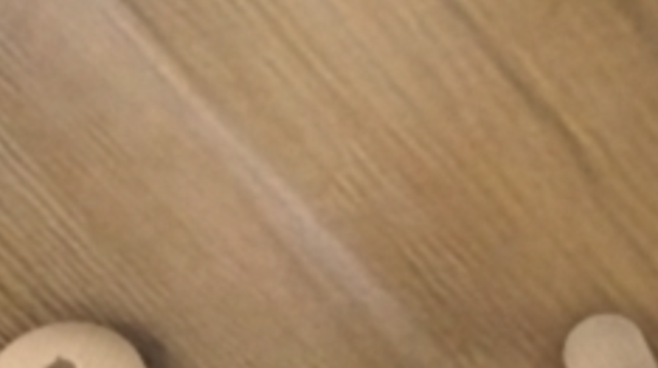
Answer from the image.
Pixel x=60, y=127 is how far from the camera?
Answer: Around 18.0 centimeters
What's the depth of pixel x=324, y=125 in this frame?
Answer: Around 17.3 centimeters
How much distance separates the camera from pixel x=482, y=35?
Answer: Around 16.5 centimeters
Estimate the distance from the camera to pixel x=268, y=335.
Answer: Around 18.8 centimeters
If you measured straight from pixel x=482, y=35 to pixel x=60, y=127 with a ruler, what would you get?
Answer: Around 11.5 centimeters
How far away does pixel x=440, y=265 sit from the point where this was shot?
Answer: Around 17.9 centimeters
For this image, determine the depth of pixel x=451, y=195.
Answer: Around 17.4 centimeters
